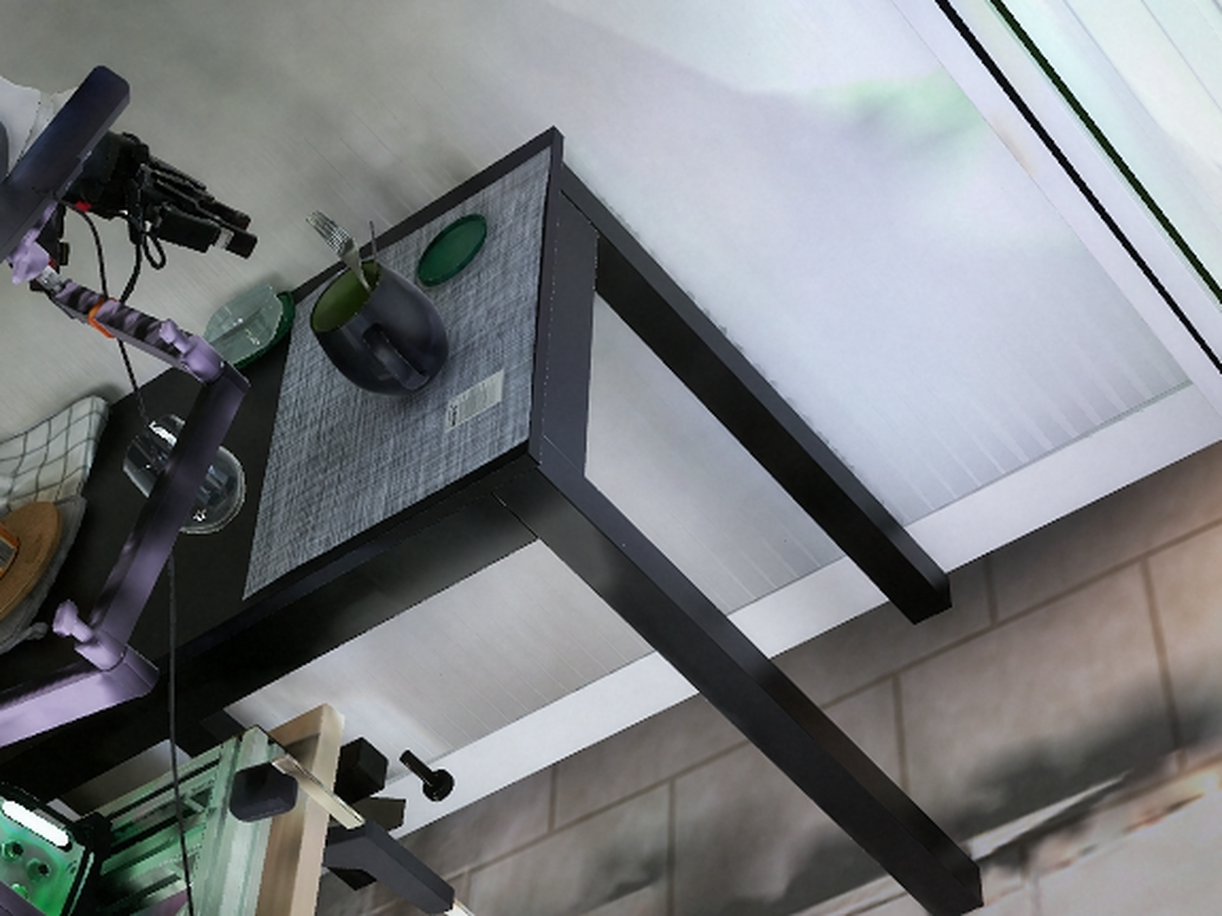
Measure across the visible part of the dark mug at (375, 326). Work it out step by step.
True size: about 13.4 cm
Endpoints: (331, 282), (431, 382)
Size in the image = sqrt((431 - 331)^2 + (382 - 282)^2) = 141 px
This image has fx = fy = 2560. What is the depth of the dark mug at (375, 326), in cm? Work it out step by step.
Depth = focal length * true size / size in the image = 2560 * 13.4 / 141 = 243.3 cm
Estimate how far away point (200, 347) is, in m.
1.67
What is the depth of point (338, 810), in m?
2.07
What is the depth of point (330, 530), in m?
2.31
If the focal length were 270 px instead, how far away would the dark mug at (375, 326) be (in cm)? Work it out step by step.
Depth = focal length * true size / size in the image = 270 * 13.4 / 141 = 25.7 cm
